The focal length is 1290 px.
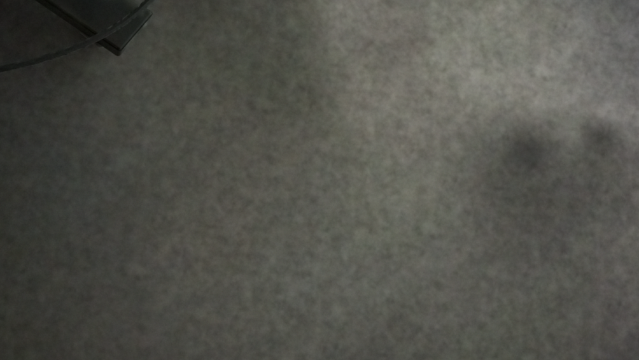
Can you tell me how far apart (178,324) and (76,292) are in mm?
141

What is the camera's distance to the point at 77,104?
5.775ft

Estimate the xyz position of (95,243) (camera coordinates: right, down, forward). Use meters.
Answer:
(-0.300, 0.085, 1.728)

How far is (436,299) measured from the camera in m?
1.785

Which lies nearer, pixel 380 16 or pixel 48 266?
pixel 48 266

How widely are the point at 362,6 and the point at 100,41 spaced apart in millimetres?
390

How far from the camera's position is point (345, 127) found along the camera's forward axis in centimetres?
181.2

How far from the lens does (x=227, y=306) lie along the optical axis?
1.739 meters

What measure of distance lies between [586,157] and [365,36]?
363mm

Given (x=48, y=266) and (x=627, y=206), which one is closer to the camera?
(x=48, y=266)

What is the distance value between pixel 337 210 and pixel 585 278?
0.367 meters

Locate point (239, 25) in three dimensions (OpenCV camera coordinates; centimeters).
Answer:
(-11.2, -21.7, 181.7)

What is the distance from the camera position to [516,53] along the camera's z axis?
187.2 cm

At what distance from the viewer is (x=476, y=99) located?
6.067 ft

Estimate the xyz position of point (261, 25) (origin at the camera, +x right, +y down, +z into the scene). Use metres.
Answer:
(-0.082, -0.218, 1.822)

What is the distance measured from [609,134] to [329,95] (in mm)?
413

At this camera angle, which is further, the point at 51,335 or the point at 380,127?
the point at 380,127

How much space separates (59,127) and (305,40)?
14.35 inches

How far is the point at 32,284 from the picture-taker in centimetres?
170.5

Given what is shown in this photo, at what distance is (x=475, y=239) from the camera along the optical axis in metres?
1.809

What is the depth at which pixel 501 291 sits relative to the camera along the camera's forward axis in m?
1.801
